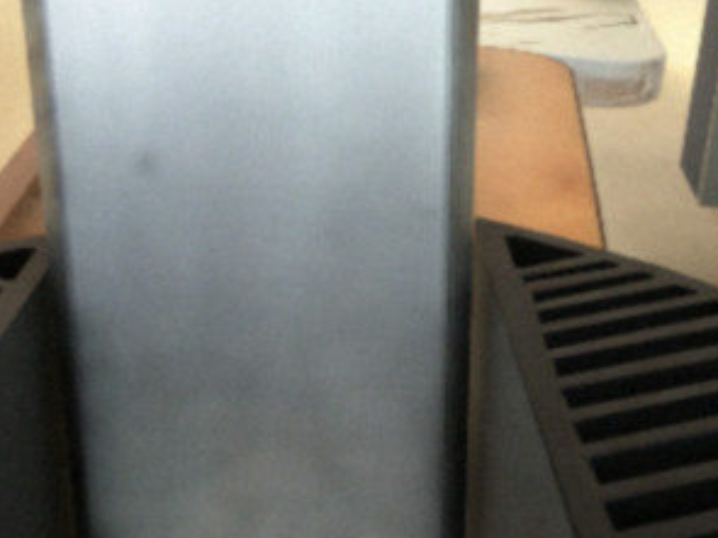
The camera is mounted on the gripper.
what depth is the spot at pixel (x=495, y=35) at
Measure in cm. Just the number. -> 81.3
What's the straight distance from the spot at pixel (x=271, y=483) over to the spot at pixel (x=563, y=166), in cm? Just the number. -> 50.7
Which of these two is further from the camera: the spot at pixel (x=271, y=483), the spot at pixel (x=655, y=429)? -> spot at pixel (x=271, y=483)
